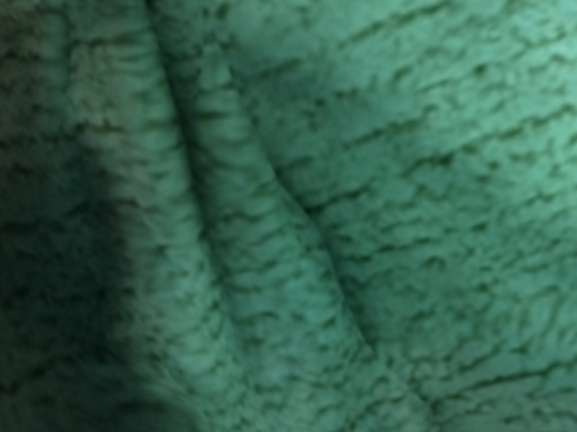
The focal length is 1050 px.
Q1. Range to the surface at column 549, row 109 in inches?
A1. 3.9

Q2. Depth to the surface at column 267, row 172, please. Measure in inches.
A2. 4.1

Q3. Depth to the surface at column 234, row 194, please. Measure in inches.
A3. 4.1

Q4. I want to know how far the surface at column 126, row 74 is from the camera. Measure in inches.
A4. 3.9

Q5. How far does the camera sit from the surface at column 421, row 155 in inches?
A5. 4.0

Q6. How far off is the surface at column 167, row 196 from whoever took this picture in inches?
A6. 4.0

